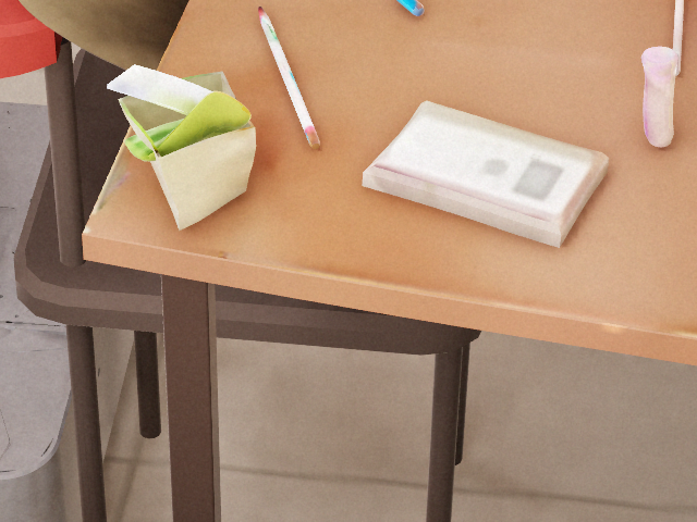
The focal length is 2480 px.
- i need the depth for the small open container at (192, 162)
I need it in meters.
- 1.53 m
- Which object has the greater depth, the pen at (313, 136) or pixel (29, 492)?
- pixel (29, 492)
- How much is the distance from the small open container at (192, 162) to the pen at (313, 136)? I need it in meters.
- 0.12 m
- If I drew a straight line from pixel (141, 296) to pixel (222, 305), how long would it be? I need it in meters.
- 0.06 m
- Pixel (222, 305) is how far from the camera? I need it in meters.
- 1.93 m
